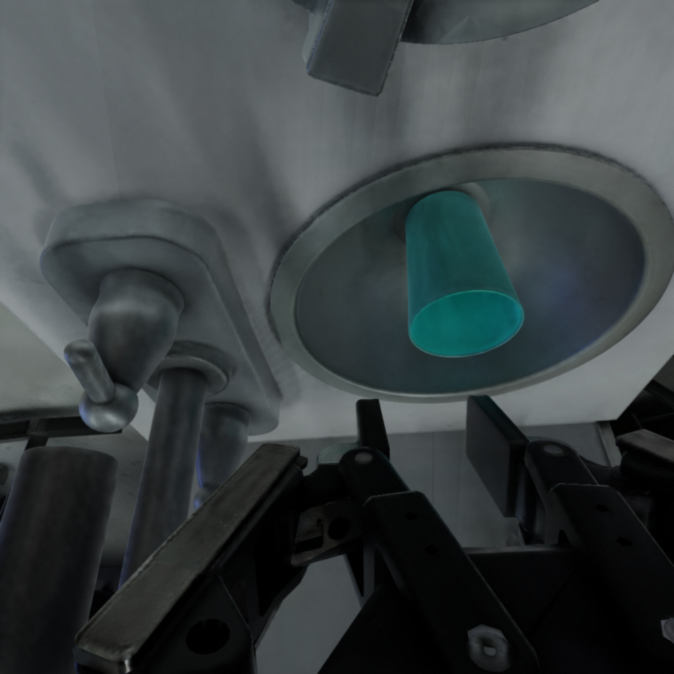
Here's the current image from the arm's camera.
How long is the turquoise cup seen at (484, 297) physically? A rough figure will do.
8 centimeters

Distance from the turquoise cup seen at (484, 297) to the faucet handle seen at (100, 362)? A rough figure will do.
17 centimeters

Is it the faucet handle seen at (100, 362) or the turquoise cup seen at (484, 297) that's closer to the camera?
the faucet handle

